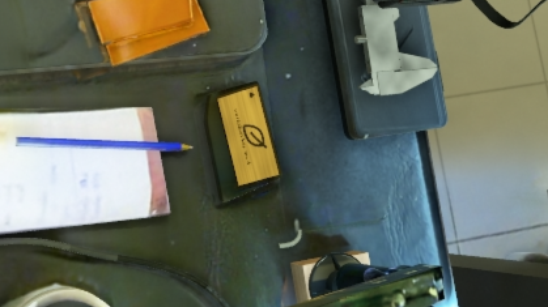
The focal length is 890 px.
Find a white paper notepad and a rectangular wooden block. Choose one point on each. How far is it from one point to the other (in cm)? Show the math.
White paper notepad: at (111, 178), depth ~ 67.9 cm
Rectangular wooden block: at (236, 115), depth ~ 70.9 cm
Gap in the image plane ~ 10.7 cm
Depth gap = 70.9 - 67.9 = 3.0 cm
Total distance = sqrt(gap in the image plane**2 + depth gap**2) = sqrt(10.7**2 + 3.0**2) = 11.1 cm
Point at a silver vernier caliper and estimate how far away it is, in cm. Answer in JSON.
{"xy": [379, 59], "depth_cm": 71.5}
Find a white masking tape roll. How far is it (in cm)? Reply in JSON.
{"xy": [85, 297], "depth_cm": 64.2}
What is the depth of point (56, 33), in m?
0.67
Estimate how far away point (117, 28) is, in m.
0.68
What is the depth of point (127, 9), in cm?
68.0
